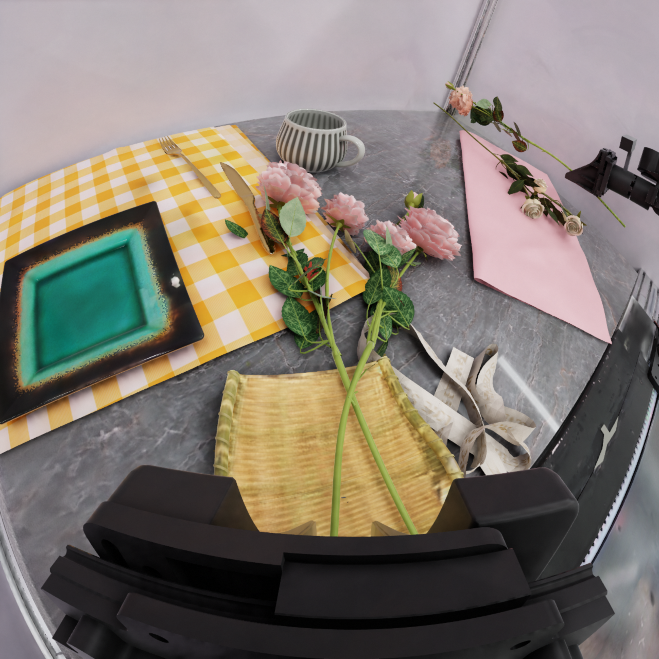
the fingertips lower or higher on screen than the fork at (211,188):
lower
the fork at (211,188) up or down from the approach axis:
up
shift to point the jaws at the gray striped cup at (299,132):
left: 64 millimeters; up: 273 millimeters
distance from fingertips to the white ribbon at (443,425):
154 millimeters
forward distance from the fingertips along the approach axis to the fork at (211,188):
310 millimeters
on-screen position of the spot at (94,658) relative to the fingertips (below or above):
below
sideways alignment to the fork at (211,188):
left: 175 millimeters
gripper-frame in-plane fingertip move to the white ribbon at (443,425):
right: 83 millimeters; down: 22 millimeters
